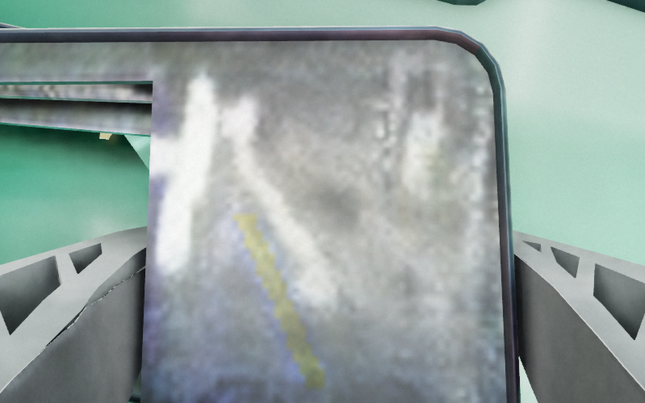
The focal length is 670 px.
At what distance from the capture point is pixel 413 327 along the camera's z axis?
0.329 ft

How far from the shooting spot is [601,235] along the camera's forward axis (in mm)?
164

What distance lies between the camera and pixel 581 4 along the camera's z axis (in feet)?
0.571

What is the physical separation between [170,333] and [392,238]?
1.43 inches

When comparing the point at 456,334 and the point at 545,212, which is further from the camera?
the point at 545,212

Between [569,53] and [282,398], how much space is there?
12.1 centimetres

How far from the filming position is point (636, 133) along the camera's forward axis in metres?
0.168

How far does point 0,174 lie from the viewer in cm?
16.9

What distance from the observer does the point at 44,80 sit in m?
0.108

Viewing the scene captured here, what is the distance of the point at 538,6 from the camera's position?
17.4cm

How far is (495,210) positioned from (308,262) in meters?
0.030

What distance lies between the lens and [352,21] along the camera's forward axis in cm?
17.4

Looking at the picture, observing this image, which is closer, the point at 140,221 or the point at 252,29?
the point at 252,29

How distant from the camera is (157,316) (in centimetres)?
10.2

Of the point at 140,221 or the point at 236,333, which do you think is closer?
the point at 236,333

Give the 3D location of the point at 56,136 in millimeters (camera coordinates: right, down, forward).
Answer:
(-67, -16, 170)

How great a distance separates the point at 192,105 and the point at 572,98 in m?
0.106

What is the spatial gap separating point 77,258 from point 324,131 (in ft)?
0.147

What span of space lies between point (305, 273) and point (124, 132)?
49 millimetres

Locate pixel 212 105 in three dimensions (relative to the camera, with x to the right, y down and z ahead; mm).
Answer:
(-17, -15, 107)

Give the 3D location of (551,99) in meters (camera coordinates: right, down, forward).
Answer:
(0.059, -0.026, 0.170)
